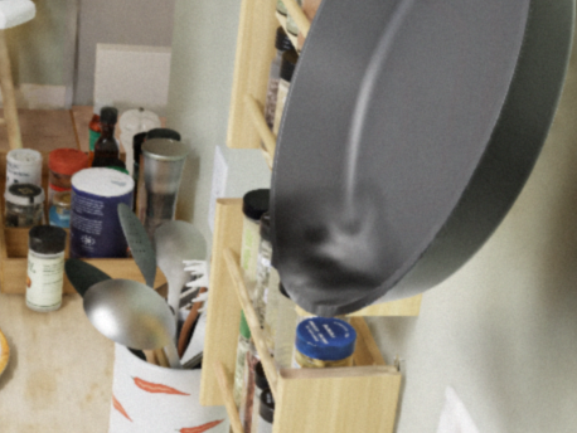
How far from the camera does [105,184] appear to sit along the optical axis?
2055 millimetres

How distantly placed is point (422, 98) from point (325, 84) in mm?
89

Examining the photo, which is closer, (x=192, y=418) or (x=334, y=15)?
(x=334, y=15)

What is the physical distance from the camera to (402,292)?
0.763 meters

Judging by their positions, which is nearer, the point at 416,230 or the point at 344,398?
the point at 416,230

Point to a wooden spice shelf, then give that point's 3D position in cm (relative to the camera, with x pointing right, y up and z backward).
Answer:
[321, 432], at (2.6, -17.3, -117.8)

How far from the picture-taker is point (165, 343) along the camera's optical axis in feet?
4.870

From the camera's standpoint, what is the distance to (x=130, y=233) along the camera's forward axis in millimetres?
1701

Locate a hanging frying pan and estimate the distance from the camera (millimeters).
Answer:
(431,48), 874 millimeters

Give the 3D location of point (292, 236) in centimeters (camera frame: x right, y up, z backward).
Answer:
(0.3, -1.2, -88.9)

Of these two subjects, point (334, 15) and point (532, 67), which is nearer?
point (532, 67)

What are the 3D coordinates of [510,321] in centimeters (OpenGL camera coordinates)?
(14.6, -6.9, -96.0)

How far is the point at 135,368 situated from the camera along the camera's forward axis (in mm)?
1612

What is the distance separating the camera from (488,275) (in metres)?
1.001

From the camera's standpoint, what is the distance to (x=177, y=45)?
2295mm

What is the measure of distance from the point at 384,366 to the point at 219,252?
0.311 meters

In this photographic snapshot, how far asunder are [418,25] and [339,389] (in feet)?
1.204

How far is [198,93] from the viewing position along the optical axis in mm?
2111

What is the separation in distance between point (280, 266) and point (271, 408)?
463 millimetres
